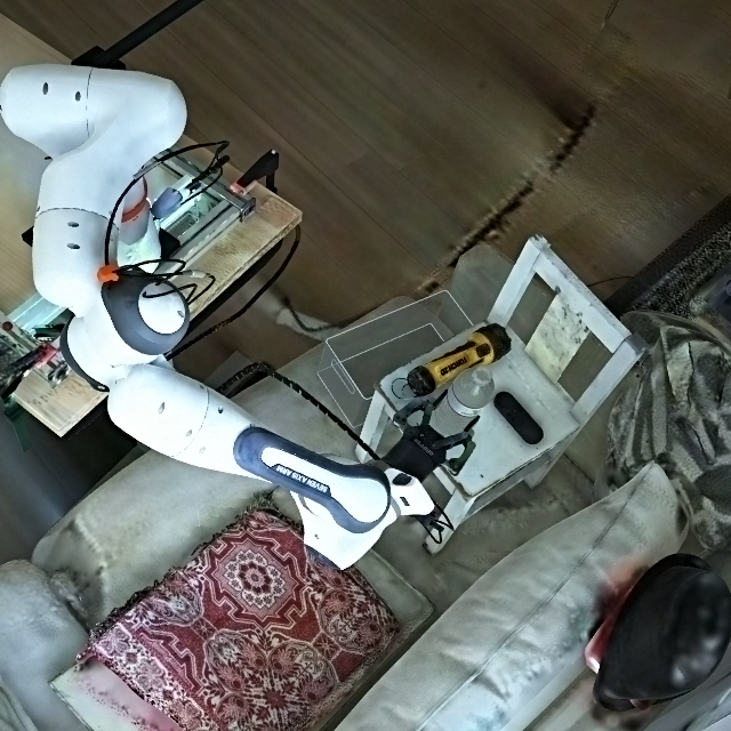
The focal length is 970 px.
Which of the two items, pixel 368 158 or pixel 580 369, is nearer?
pixel 580 369

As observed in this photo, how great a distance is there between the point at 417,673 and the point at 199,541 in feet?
1.802

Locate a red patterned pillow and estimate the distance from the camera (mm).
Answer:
(235, 618), 1641 mm

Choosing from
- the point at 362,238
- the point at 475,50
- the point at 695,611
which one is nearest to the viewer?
the point at 695,611

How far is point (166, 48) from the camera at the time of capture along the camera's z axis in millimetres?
3097

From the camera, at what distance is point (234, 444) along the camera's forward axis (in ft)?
4.294

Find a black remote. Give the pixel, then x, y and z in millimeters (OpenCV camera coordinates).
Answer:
[521, 415], at (275, 88, 1712)

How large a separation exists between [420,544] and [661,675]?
0.627 m

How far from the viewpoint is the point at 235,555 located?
5.572 ft

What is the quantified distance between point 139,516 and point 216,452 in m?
0.532

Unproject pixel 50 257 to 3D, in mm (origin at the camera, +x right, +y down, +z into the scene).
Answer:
(-401, -138, 1237)

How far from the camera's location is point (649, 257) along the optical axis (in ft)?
9.363

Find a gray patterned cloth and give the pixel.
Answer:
(655, 392)

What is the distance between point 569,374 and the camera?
1.933 meters

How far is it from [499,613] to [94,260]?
0.787m

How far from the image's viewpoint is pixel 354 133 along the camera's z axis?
9.811ft

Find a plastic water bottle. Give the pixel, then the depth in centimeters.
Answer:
(464,395), 152.8 centimeters

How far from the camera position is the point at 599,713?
1423mm

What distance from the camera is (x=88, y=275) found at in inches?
49.03

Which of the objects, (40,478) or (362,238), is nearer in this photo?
(40,478)

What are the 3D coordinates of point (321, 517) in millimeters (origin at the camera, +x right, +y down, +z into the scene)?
(-67, 231, 1471)

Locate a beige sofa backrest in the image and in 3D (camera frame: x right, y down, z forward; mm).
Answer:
(495, 625), at (195, 391, 1458)
